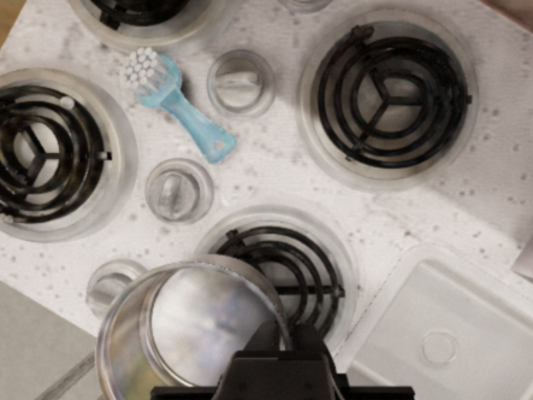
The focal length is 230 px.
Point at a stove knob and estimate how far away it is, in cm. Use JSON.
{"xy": [167, 188], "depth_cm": 16.3}
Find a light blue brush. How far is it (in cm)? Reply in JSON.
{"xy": [154, 80], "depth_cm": 15.6}
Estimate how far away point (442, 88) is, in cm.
16.2
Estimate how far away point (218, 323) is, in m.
0.14
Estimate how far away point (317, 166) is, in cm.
18.3
